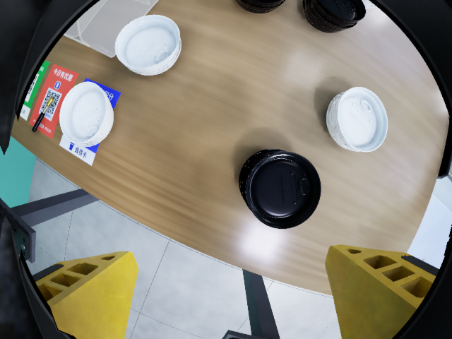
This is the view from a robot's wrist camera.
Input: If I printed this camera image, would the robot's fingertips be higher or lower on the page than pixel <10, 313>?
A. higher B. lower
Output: A. higher
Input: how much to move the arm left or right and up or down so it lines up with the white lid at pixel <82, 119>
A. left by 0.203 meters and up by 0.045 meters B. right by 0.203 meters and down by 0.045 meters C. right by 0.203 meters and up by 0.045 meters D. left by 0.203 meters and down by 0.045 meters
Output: A. left by 0.203 meters and up by 0.045 meters
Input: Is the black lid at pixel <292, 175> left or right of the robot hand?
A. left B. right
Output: B. right
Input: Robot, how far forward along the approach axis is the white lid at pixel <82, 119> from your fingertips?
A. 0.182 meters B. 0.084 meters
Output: A. 0.182 meters
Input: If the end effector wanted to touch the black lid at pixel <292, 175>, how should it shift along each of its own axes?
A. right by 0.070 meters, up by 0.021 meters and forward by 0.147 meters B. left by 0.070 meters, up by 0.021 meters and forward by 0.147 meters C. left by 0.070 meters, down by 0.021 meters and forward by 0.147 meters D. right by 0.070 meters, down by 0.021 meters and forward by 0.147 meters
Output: D. right by 0.070 meters, down by 0.021 meters and forward by 0.147 meters
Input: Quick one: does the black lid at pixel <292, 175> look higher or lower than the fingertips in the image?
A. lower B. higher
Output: B. higher
